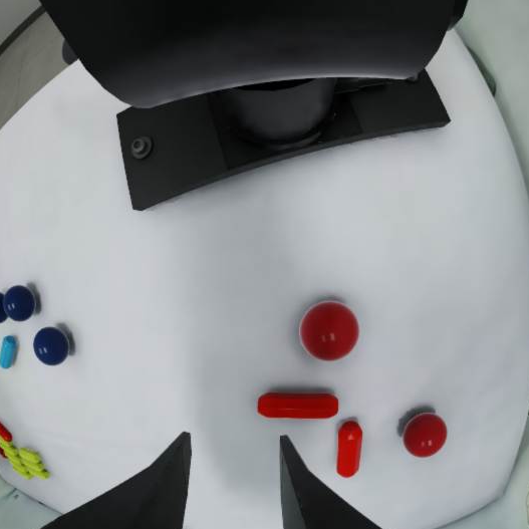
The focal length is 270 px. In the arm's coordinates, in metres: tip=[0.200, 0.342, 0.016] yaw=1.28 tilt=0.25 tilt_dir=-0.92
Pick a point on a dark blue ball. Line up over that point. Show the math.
Dark blue ball: at (53, 342)
Where the gripper would land: (260, 375)
Offset right in the image ≈ -0.162 m
Offset up in the image ≈ 0.012 m
Image right, in the arm's axes = (cos(yaw), sin(yaw)) = (cos(1.28), sin(1.28)) = (0.287, 0.958)
Image up, in the arm's axes = (-sin(yaw), cos(yaw)) = (-0.958, 0.287)
Move = offset right * image right + offset up * image up = -0.162 * (0.287, 0.958) + 0.012 * (-0.958, 0.287) = (-0.058, -0.152) m
Goal = tip + move = (0.200, 0.342) + (-0.058, -0.152) = (0.142, 0.190) m
Length of the move = sqrt((-0.058)^2 + (-0.152)^2) = 0.163 m
Already lined up (within 0.02 m)? 0.163 >= 0.02, so no
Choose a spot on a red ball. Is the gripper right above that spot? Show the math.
Red ball: at (329, 339)
Where the gripper would land: (260, 375)
Offset right in the image ≈ 0.038 m
Offset up in the image ≈ 0.041 m
Image right, in the arm's axes = (cos(yaw), sin(yaw)) = (cos(1.28), sin(1.28)) = (0.287, 0.958)
Image up, in the arm's axes = (-sin(yaw), cos(yaw)) = (-0.958, 0.287)
Move = offset right * image right + offset up * image up = 0.038 * (0.287, 0.958) + 0.041 * (-0.958, 0.287) = (-0.028, 0.048) m
Goal = tip + move = (0.200, 0.342) + (-0.028, 0.048) = (0.172, 0.390) m
Length of the move = sqrt((-0.028)^2 + 0.048^2) = 0.056 m
Lined up (within 0.02 m)? 0.056 >= 0.02, so no
